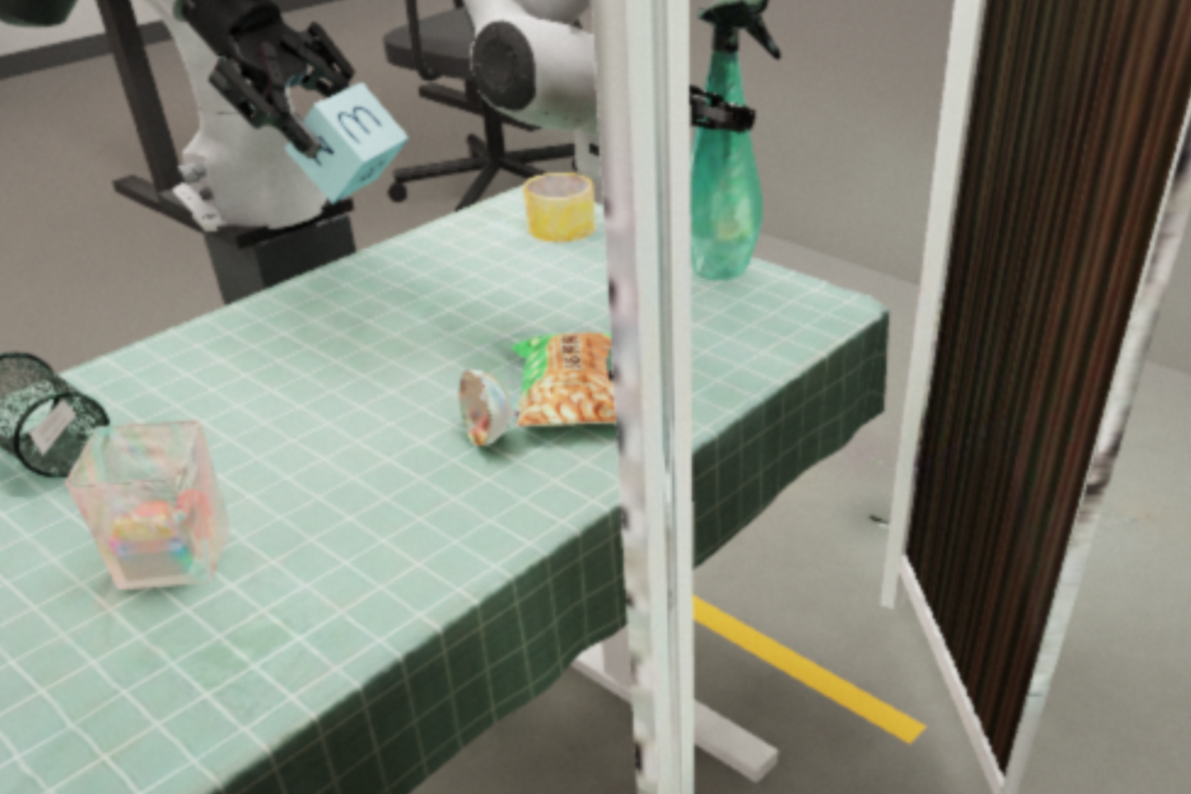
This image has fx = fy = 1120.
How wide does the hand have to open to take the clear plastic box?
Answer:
About 106 mm
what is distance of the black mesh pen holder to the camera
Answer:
About 988 mm
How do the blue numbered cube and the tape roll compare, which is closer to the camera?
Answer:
The blue numbered cube
